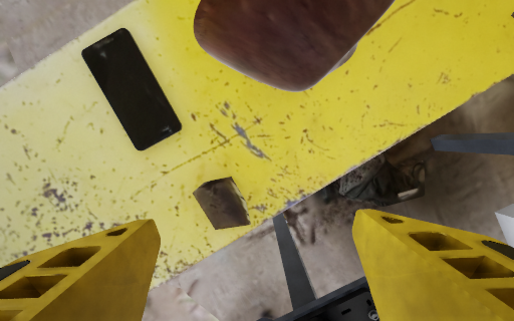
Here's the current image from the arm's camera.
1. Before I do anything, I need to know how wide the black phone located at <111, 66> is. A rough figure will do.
7 centimeters
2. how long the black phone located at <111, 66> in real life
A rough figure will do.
15 centimeters
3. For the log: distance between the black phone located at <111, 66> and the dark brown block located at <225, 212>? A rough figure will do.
24 centimeters
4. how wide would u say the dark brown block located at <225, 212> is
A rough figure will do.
5 centimeters
